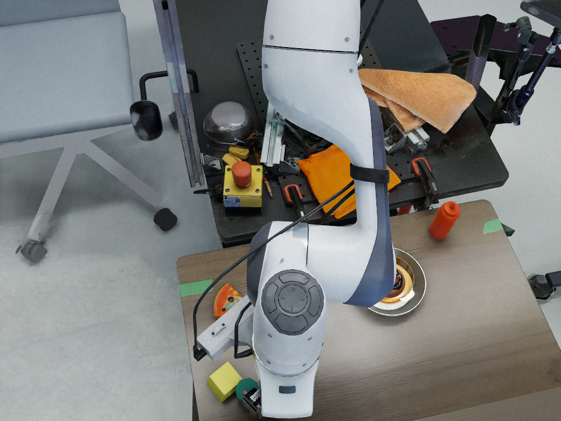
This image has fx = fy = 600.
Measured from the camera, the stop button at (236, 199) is 114 cm away.
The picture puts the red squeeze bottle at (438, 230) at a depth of 113 cm.
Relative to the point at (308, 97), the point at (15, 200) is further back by 136 cm.
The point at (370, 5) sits 149 cm from the camera.
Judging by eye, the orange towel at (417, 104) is 122 cm from the camera.
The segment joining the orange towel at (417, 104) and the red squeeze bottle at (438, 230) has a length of 27 cm.
